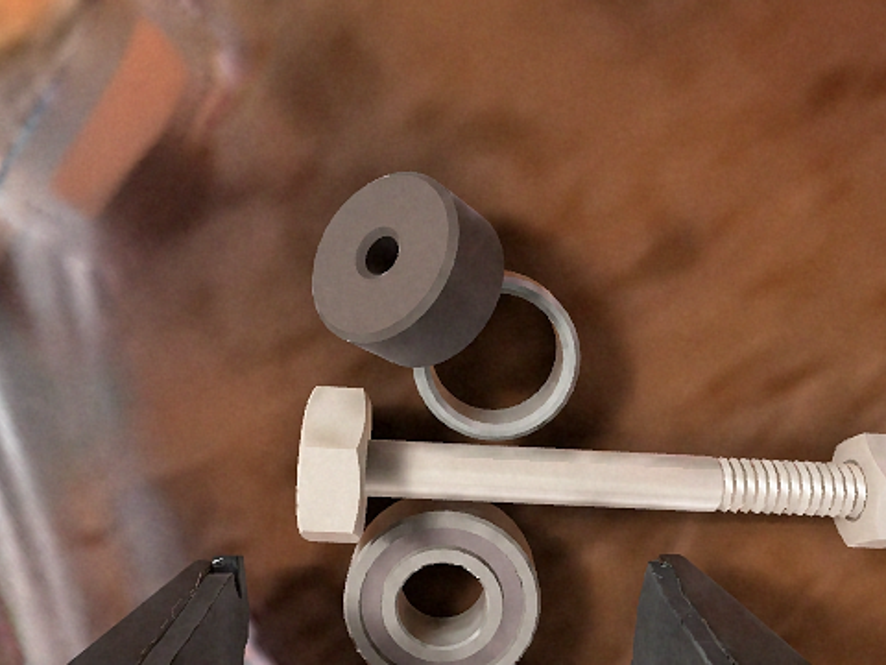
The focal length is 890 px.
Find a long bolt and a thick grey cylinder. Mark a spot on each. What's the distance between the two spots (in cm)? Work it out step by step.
Long bolt: pixel (859, 490), depth ≈ 9.4 cm
Thick grey cylinder: pixel (429, 276), depth ≈ 7.9 cm
Difference across the image ≈ 5.0 cm
Depth difference = 9.4 - 7.9 = 1.5 cm
Total distance = √(difference across the image² + depth difference²) = √(5.0² + 1.5²) = 5.2 cm
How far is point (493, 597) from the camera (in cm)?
9.6
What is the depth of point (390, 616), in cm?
9.7
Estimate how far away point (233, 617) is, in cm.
9.1
